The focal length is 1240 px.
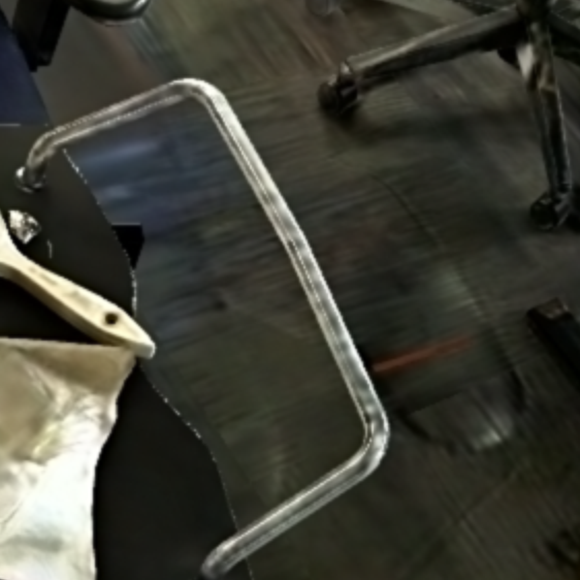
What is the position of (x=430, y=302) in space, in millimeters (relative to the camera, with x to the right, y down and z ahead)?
(202, 18, 1772)

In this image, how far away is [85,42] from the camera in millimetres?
1927

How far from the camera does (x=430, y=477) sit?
1.583 m

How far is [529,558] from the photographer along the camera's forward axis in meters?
1.541

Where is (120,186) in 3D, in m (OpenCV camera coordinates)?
(-0.232, -0.140, 1.766)

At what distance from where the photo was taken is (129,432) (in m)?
0.686

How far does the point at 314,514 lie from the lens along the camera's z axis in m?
1.509

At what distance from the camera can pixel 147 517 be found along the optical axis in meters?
0.656

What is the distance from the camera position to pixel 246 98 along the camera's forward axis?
193.9 centimetres

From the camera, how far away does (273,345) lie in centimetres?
165.7

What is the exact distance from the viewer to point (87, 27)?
1948 millimetres

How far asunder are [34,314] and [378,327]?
1.036 meters

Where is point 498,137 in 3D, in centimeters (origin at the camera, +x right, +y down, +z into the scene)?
(34.1, -24.8, 203.0)
